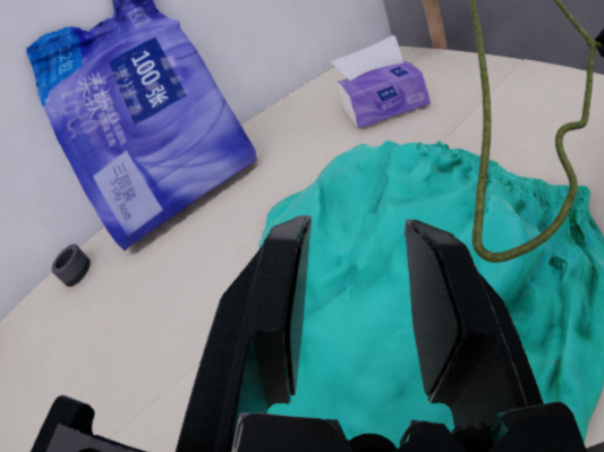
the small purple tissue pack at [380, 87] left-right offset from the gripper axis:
4.8 centimetres right
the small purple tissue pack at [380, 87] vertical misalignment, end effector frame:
5.2 centimetres down
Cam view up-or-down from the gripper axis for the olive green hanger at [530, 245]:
Down
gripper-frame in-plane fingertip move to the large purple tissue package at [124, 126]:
29.7 centimetres left, 6.5 centimetres down
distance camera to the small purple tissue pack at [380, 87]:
49.2 centimetres
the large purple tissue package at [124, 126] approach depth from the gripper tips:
29.9 centimetres
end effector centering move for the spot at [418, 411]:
5.0 centimetres right, 16.0 centimetres down
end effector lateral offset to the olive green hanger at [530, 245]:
7.3 centimetres right
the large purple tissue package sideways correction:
29.7 centimetres left
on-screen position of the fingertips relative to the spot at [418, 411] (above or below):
Above
